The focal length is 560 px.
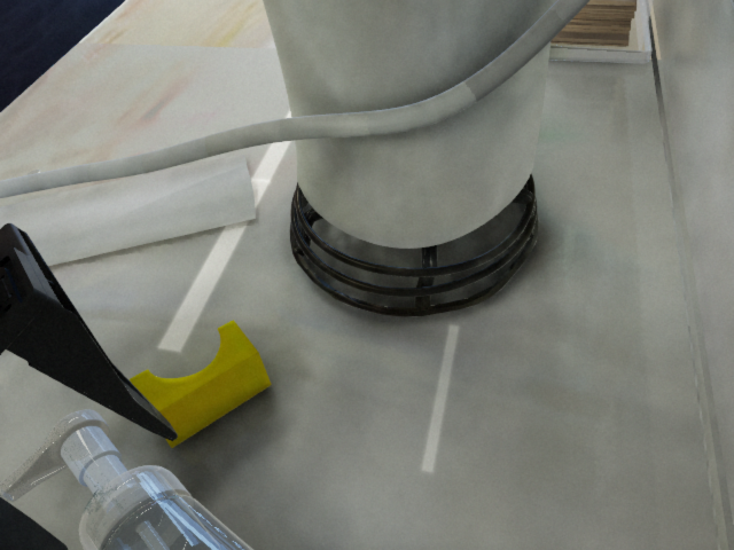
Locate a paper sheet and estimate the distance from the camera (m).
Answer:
(157,195), 0.433 m

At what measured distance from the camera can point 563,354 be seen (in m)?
0.312

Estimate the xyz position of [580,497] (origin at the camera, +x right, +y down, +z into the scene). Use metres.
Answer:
(0.100, 0.104, 0.262)

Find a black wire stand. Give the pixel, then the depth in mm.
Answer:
(302,245), 356 mm

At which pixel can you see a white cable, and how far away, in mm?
(515, 62), 228 mm

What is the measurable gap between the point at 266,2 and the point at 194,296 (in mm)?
191

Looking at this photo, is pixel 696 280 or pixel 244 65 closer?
pixel 696 280

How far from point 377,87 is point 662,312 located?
0.694ft

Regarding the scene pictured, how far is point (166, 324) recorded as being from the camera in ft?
1.160

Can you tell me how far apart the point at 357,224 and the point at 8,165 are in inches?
14.15

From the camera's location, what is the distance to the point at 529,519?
0.258 metres

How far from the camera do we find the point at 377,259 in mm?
372

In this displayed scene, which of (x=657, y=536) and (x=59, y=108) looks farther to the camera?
(x=59, y=108)

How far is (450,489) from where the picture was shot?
0.270m

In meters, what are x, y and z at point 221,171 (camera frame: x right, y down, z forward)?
(-0.115, -0.082, 0.445)

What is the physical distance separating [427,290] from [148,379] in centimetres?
15.7

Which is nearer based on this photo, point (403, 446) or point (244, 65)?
point (403, 446)

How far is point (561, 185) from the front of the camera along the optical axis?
400mm

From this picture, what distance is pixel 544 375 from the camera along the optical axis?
305 mm

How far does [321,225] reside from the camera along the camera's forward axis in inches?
15.69

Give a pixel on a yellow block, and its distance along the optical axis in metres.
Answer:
(234, 355), 0.294 metres
